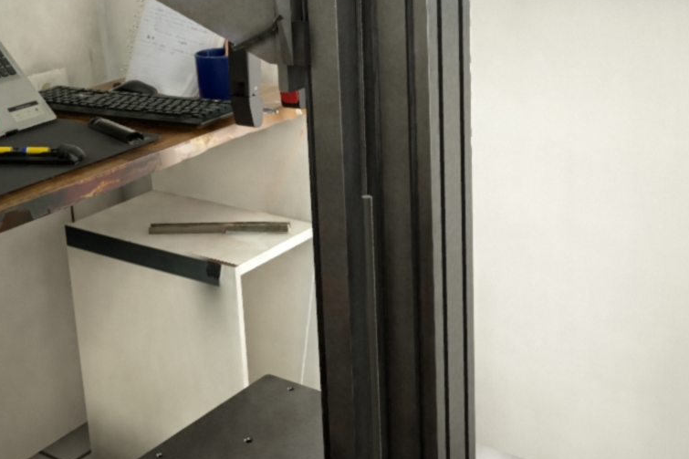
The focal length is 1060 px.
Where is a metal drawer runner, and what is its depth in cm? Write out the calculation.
Pixel: (187, 228)
Opposite edges: (148, 229), (290, 226)
Apparent size = √((290 - 148)² + (229 - 226)²) = 142 px
Actual size ≈ 26.1 cm
Distance = focal length × actual size / apparent size = 1060 × 26.1 / 142 = 194.8 cm
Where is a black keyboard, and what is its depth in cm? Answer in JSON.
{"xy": [87, 105], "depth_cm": 182.0}
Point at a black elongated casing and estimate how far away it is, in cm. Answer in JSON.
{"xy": [106, 128], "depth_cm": 168.3}
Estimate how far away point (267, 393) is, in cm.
156.6
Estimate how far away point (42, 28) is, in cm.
208.7
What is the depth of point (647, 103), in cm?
153.5
